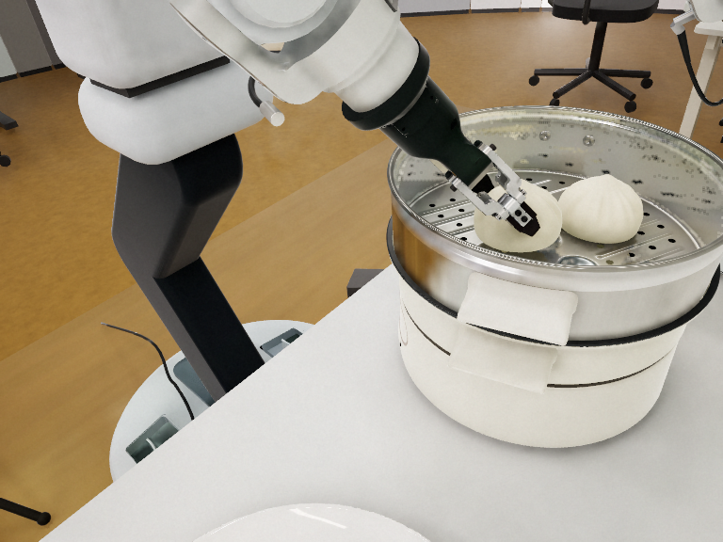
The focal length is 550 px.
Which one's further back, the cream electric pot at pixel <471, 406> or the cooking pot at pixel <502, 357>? cream electric pot
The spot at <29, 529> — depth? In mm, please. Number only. 1267
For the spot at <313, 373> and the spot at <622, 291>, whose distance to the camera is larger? spot at <313, 373>
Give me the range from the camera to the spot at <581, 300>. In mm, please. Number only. 387
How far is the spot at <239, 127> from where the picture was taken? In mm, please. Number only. 794
